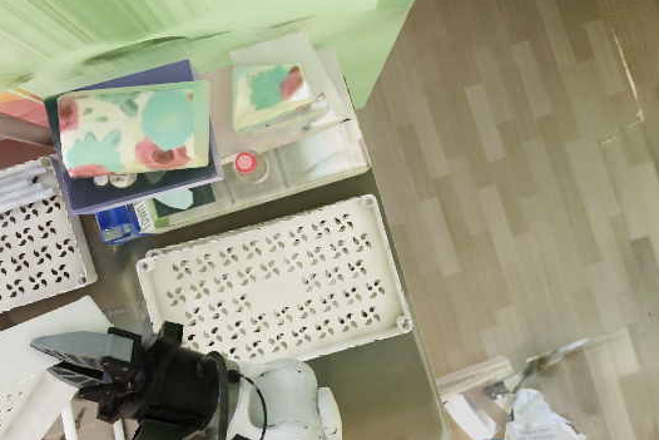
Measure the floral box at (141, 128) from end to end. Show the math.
Physical size ≈ 15.9 cm
Endpoints: (60, 136), (208, 122)
Size in the image = √((208 - 60)² + (136 - 122)²) = 149 px
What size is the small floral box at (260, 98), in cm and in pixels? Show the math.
Physical size ≈ 9.4 cm
Endpoints: (231, 101), (311, 93)
Size in the image = √((311 - 231)² + (101 - 93)²) = 80 px
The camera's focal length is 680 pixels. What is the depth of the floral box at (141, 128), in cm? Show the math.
Distance from the camera = focal length · physical size / size in the image = 680 · 15.9 / 149 = 72.6 cm
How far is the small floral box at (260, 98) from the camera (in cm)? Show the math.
Distance from the camera = focal length · physical size / size in the image = 680 · 9.4 / 80 = 79.9 cm
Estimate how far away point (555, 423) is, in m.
1.718
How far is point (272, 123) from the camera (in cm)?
84.7
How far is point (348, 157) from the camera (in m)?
0.953
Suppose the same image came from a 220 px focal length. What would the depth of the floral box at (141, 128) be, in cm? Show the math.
Distance from the camera = focal length · physical size / size in the image = 220 · 15.9 / 149 = 23.5 cm
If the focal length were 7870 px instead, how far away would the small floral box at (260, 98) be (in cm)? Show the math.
Distance from the camera = focal length · physical size / size in the image = 7870 · 9.4 / 80 = 924.7 cm
